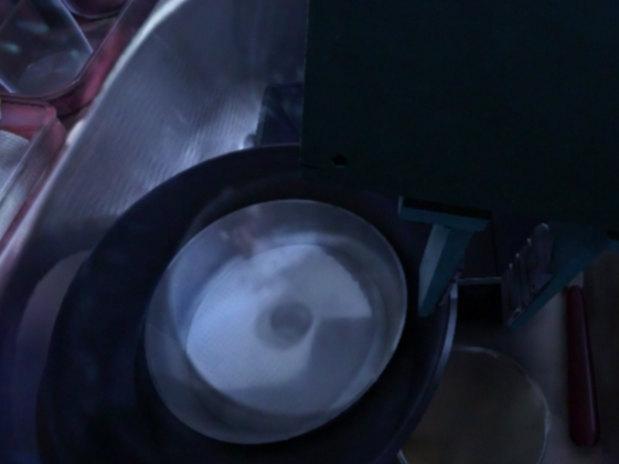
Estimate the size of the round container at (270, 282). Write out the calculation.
Real span ≈ 13.7 cm
Edge pixels: (146, 322), (404, 322)
Apparent span = 404 − 146 = 258 px
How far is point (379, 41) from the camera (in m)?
0.107
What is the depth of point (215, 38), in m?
0.430
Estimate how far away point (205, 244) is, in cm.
31.7
